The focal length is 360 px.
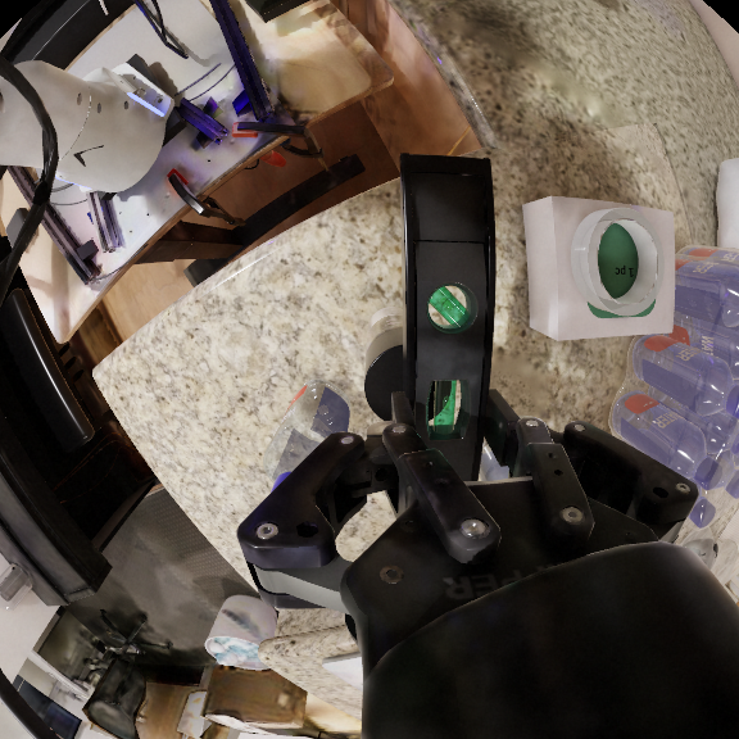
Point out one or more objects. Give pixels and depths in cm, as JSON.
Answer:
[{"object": "white plastic bag", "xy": [735, 227], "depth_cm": 25.0}, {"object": "clear tape roll", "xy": [640, 288], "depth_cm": 26.9}]

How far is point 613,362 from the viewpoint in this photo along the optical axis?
376 mm

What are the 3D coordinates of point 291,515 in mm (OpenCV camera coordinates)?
(-19, 36, 82)

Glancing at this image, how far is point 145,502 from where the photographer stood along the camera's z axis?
1.483 m

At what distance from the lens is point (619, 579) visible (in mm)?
31

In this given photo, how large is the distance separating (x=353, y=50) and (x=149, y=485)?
1.669 meters

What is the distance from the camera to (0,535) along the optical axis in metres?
0.615

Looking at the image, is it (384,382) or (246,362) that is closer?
(384,382)

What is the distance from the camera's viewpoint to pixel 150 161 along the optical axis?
0.354 meters

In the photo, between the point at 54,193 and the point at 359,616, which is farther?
the point at 54,193

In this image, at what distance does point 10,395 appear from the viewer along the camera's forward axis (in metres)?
0.935

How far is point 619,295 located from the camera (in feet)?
0.940

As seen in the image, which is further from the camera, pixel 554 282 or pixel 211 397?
pixel 211 397

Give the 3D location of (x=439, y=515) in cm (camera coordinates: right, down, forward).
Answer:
(1.6, 3.3, 7.5)

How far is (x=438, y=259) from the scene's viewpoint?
141 mm

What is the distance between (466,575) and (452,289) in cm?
32.5

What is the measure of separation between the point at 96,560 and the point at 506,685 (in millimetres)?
1281

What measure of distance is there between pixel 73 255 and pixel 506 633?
65.1cm
